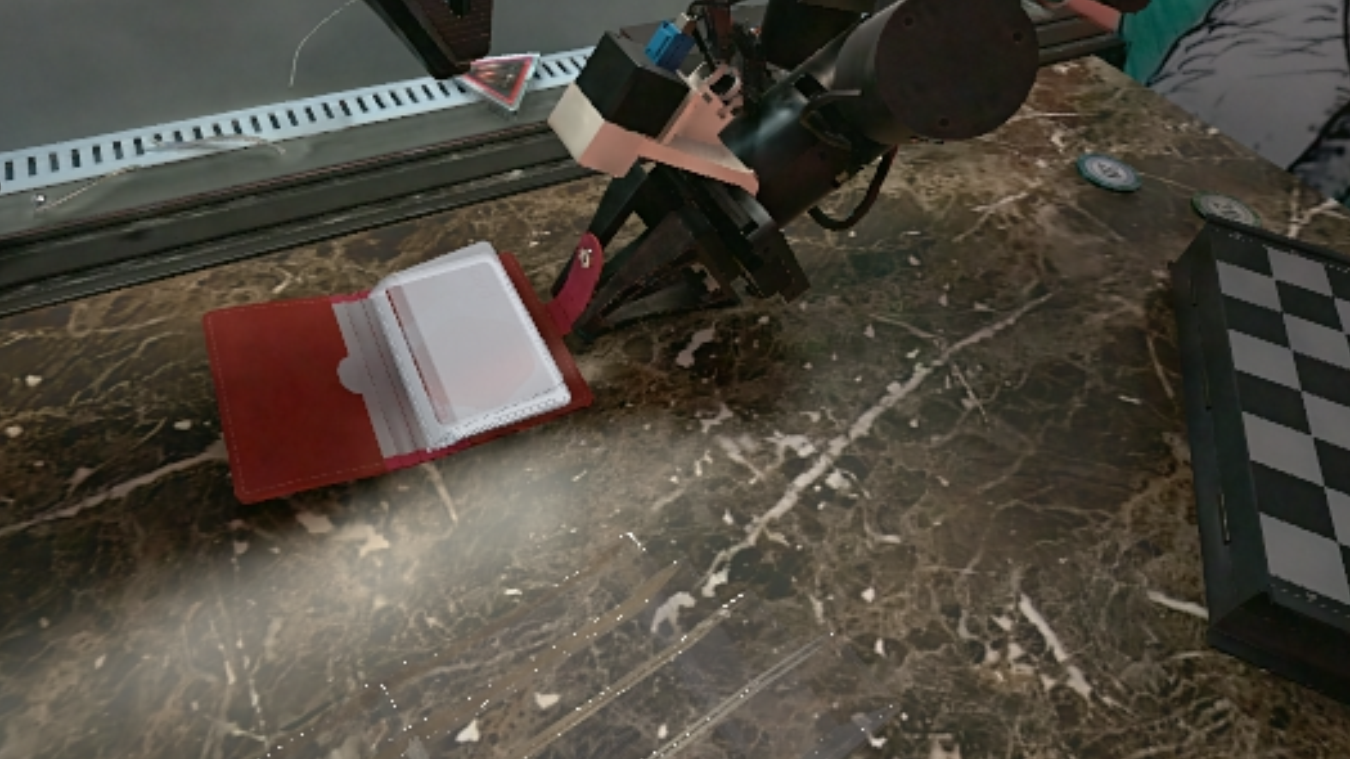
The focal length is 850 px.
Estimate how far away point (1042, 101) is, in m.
0.62
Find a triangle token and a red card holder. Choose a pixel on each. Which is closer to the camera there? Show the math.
Triangle token: pixel (484, 81), depth: about 56.0 cm
Red card holder: pixel (279, 366), depth: about 37.5 cm
Depths: 37.5 < 56.0
Answer: red card holder
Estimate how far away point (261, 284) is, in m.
0.42
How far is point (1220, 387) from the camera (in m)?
0.39
